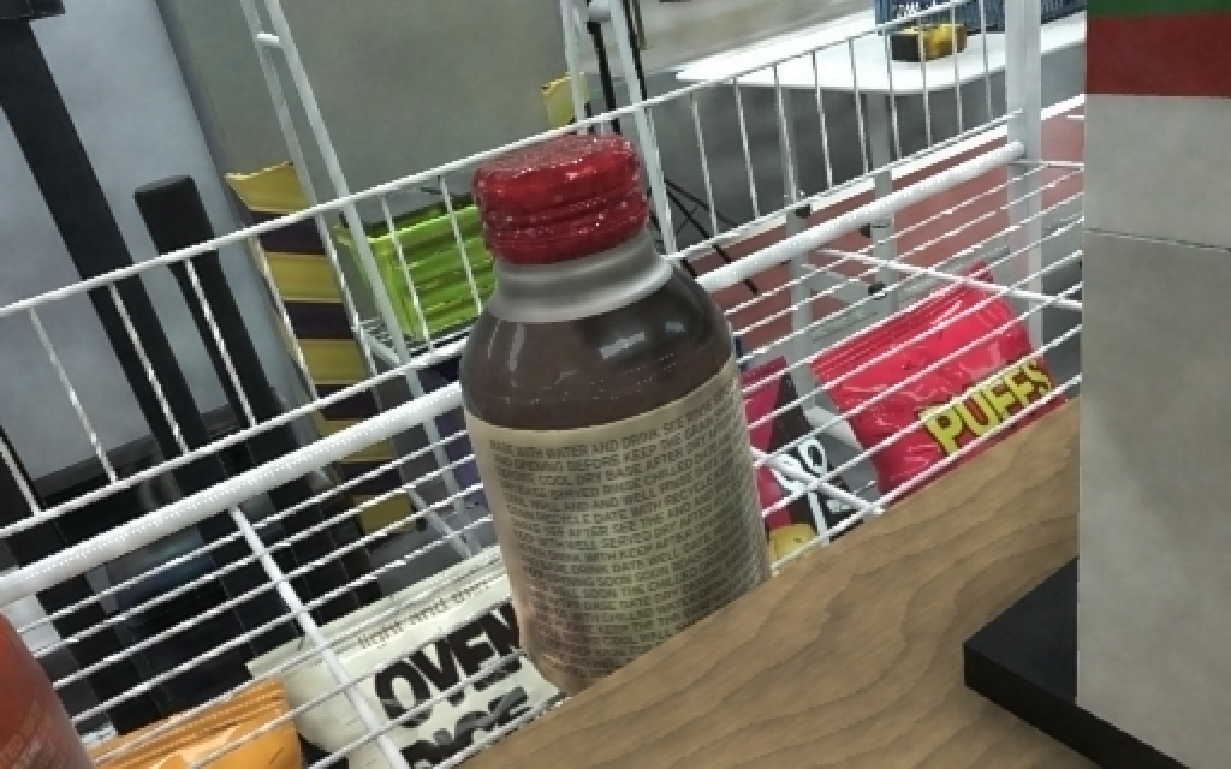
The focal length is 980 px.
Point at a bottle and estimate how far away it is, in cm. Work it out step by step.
Location: (667, 537)
Endpoints: (483, 490), (747, 426)
Span in the image = sqrt((747 - 483)**2 + (490 - 426)**2) = 272 px
Actual span ~ 6.3 cm
Distance = focal length * actual span / span in the image = 980 * 6.3 / 272 = 22.7 cm
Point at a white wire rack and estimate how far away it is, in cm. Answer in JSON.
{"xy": [1030, 236], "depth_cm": 62.2}
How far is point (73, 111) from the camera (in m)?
1.619
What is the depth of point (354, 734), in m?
0.426
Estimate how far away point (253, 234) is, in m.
0.367
